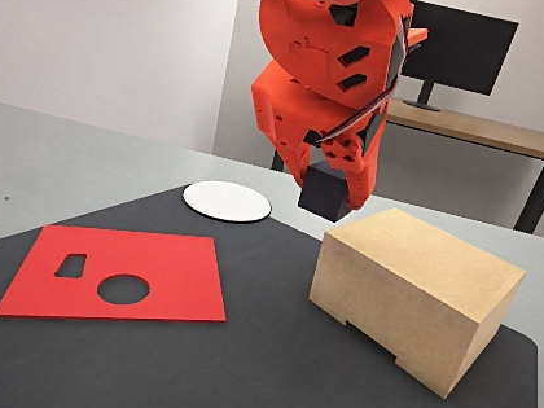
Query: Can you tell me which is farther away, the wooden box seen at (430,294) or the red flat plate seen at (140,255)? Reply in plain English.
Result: The red flat plate, it's more distant.
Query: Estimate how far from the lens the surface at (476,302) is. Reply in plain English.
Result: 27.9 centimeters from the camera.
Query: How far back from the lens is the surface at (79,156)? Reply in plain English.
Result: Depth: 54.3 centimeters.
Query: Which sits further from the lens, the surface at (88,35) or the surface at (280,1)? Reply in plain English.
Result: I'd go with the surface at (88,35).
